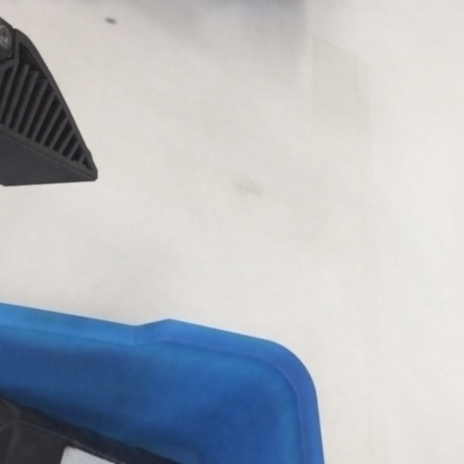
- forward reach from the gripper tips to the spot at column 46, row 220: 17.7 centimeters
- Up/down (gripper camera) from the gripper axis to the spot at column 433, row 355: Down
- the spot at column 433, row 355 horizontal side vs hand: Right
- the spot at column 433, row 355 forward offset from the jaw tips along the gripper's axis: 31.0 centimeters
